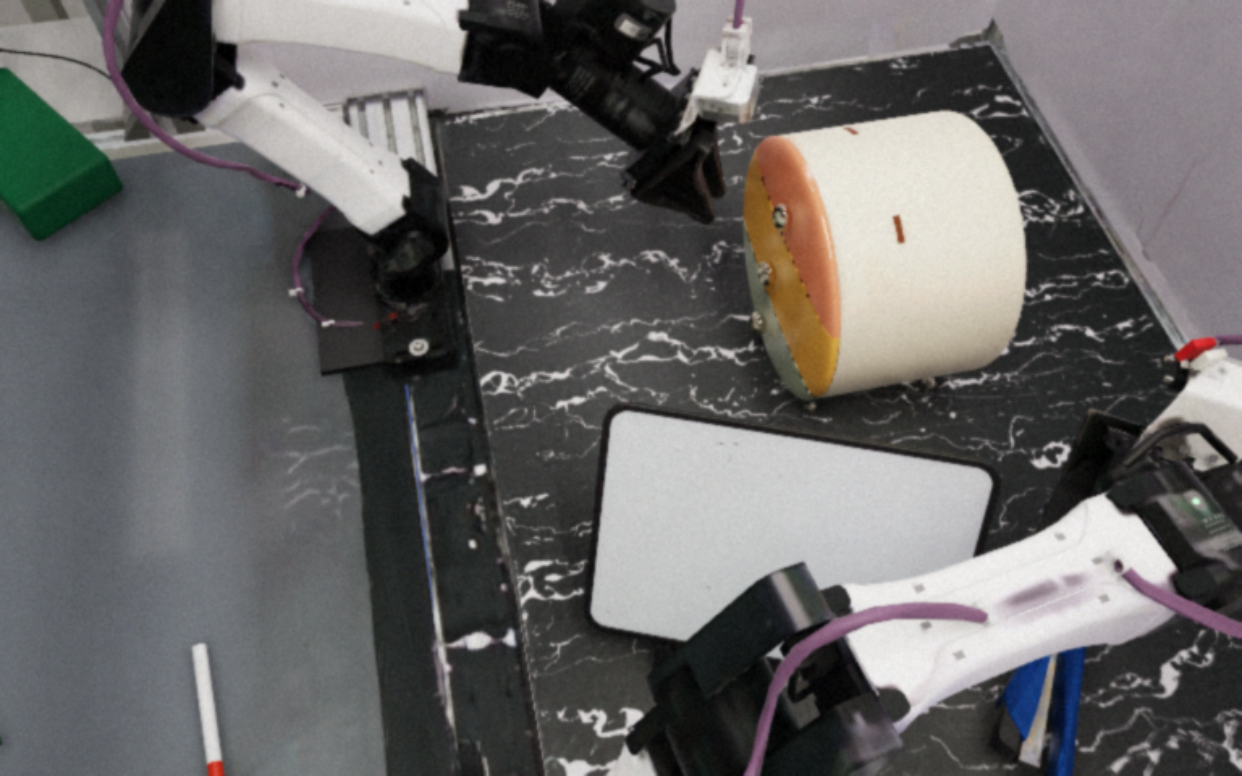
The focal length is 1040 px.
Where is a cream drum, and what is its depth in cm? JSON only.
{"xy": [891, 257], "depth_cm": 82.9}
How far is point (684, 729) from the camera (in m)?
0.50
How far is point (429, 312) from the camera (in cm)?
105.5
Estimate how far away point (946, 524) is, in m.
0.79
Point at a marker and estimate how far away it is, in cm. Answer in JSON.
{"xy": [199, 665], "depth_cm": 86.7}
